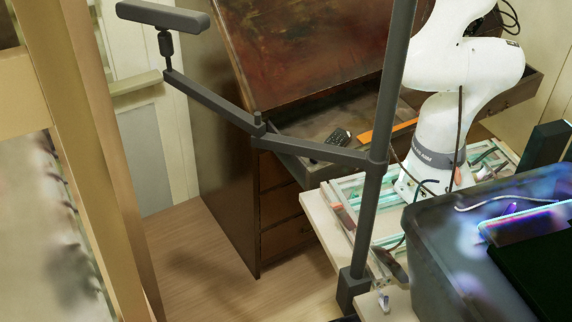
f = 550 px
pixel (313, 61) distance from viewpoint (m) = 1.61
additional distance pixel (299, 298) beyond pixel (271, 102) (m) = 0.50
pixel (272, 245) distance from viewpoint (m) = 2.00
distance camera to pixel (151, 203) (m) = 2.29
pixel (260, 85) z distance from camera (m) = 1.54
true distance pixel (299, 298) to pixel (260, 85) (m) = 0.89
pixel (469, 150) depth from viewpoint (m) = 1.44
